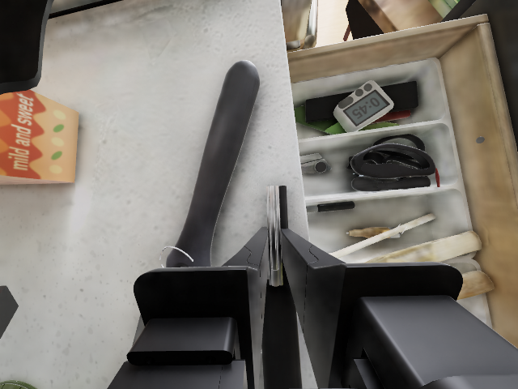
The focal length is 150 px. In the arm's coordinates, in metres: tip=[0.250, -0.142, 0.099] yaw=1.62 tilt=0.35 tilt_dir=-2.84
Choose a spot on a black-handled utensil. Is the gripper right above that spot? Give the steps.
Black-handled utensil: at (246, 77)
Spot straight below the gripper: (272, 230)
Offset right in the image ≈ -0.014 m
Offset up in the image ≈ 0.115 m
Image right, in the arm's axes = (cos(yaw), sin(yaw)) = (cos(1.62), sin(1.62)) = (-0.049, 0.999)
Image up, in the arm's axes = (-sin(yaw), cos(yaw)) = (-0.999, -0.049)
Move = offset right × image right + offset up × image up = -0.014 × (-0.049, 0.999) + 0.115 × (-0.999, -0.049) = (-0.114, -0.020) m
Target = tip + move = (0.250, -0.142) + (-0.114, -0.020) = (0.136, -0.162) m
Distance to move = √((-0.114)² + (-0.020)²) = 0.116 m
Lined up (within 0.02 m)? 0.116 ≥ 0.02, so no
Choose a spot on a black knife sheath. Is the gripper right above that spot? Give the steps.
Black knife sheath: at (324, 105)
Spot straight below the gripper: (272, 230)
Offset right in the image ≈ 0.091 m
Offset up in the image ≈ 0.185 m
Image right, in the arm's axes = (cos(yaw), sin(yaw)) = (cos(1.62), sin(1.62)) = (-0.049, 0.999)
Image up, in the arm's axes = (-sin(yaw), cos(yaw)) = (-0.999, -0.049)
Move = offset right × image right + offset up × image up = 0.091 × (-0.049, 0.999) + 0.185 × (-0.999, -0.049) = (-0.189, 0.082) m
Target = tip + move = (0.250, -0.142) + (-0.189, 0.082) = (0.061, -0.060) m
Distance to move = √((-0.189)² + 0.082²) = 0.206 m
Lined up (within 0.02 m)? 0.206 ≥ 0.02, so no
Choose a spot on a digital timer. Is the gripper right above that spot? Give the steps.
Digital timer: at (363, 110)
Spot straight below the gripper: (272, 230)
Offset right in the image ≈ 0.143 m
Offset up in the image ≈ 0.159 m
Image right, in the arm's axes = (cos(yaw), sin(yaw)) = (cos(1.62), sin(1.62)) = (-0.049, 0.999)
Image up, in the arm's axes = (-sin(yaw), cos(yaw)) = (-0.999, -0.049)
Move = offset right × image right + offset up × image up = 0.143 × (-0.049, 0.999) + 0.159 × (-0.999, -0.049) = (-0.166, 0.135) m
Target = tip + move = (0.250, -0.142) + (-0.166, 0.135) = (0.084, -0.007) m
Distance to move = √((-0.166)² + 0.135²) = 0.214 m
Lined up (within 0.02 m)? 0.214 ≥ 0.02, so no
